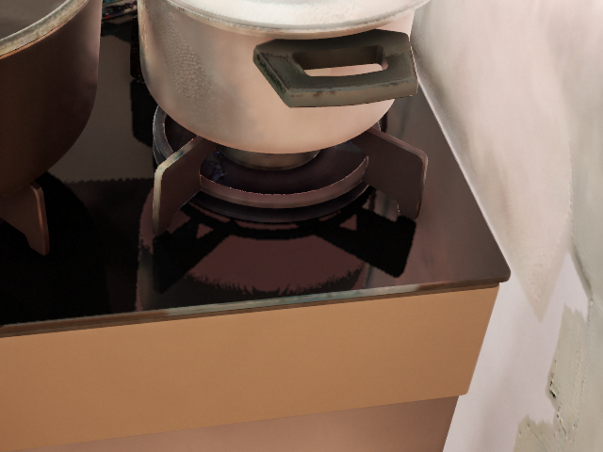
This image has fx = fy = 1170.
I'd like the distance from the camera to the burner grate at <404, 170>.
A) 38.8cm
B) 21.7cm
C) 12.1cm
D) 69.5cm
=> D) 69.5cm
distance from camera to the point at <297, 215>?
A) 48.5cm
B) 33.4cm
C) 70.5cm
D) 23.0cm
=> C) 70.5cm
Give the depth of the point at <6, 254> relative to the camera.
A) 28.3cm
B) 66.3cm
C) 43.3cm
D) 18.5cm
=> B) 66.3cm
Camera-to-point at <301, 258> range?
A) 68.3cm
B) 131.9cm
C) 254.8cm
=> A) 68.3cm
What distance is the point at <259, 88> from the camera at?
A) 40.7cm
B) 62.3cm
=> B) 62.3cm
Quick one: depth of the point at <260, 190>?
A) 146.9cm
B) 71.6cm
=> B) 71.6cm
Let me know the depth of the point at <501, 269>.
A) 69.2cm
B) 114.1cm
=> A) 69.2cm
